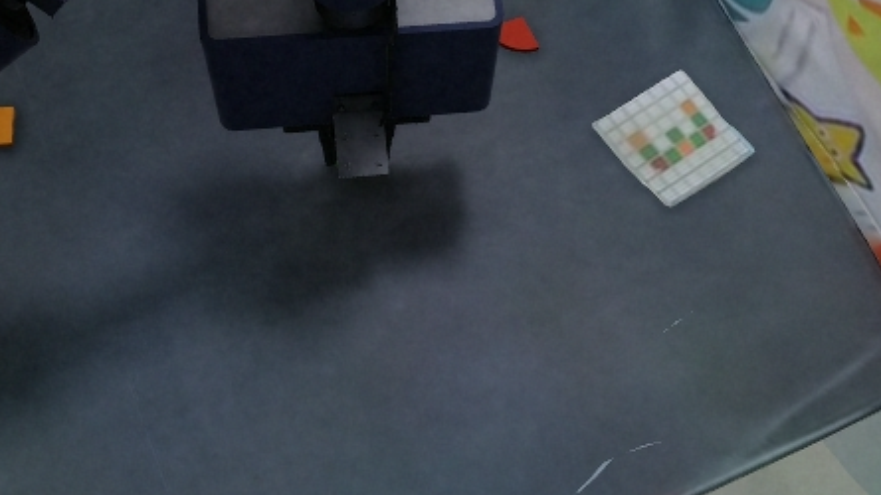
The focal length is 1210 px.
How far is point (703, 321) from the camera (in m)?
0.733
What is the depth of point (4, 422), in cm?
67.3
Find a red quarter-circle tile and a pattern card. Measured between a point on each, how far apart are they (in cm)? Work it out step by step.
Red quarter-circle tile: at (509, 38), depth ≈ 80.4 cm
Pattern card: at (654, 133), depth ≈ 78.4 cm
Difference across the image ≈ 11.4 cm
Depth difference = 80.4 - 78.4 = 2.0 cm
Distance = sqrt(difference across the image^2 + depth difference^2) = sqrt(11.4^2 + 2.0^2) = 11.6 cm
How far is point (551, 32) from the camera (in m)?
0.814
